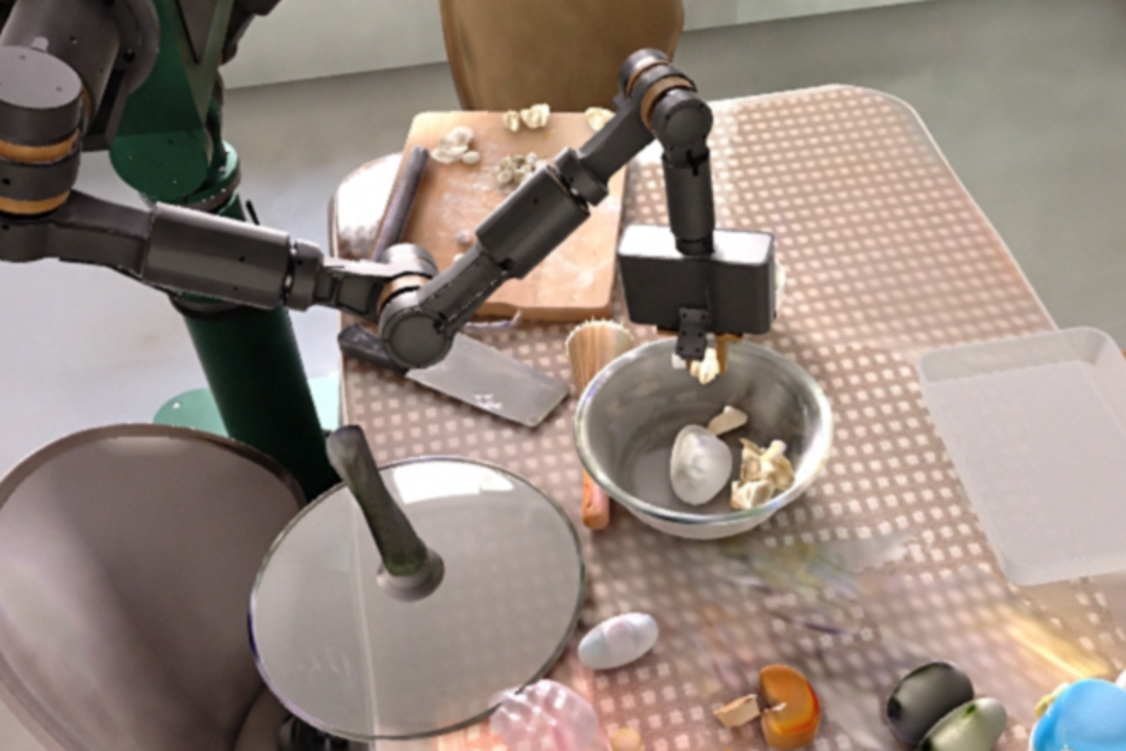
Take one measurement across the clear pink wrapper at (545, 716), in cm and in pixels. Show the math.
Physical size ≈ 7.4 cm
Endpoints: (512, 750), (572, 691)
Apparent size = √((572 − 512)² + (750 − 691)²) = 84 px
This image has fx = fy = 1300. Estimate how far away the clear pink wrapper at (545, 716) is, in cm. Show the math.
Distance = focal length × physical size / apparent size = 1300 × 7.4 / 84 = 114.5 cm
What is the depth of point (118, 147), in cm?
144.3
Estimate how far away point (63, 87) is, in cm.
103.8
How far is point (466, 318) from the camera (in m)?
1.18
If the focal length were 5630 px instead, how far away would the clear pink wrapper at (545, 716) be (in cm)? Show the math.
Distance = focal length × physical size / apparent size = 5630 × 7.4 / 84 = 496.0 cm
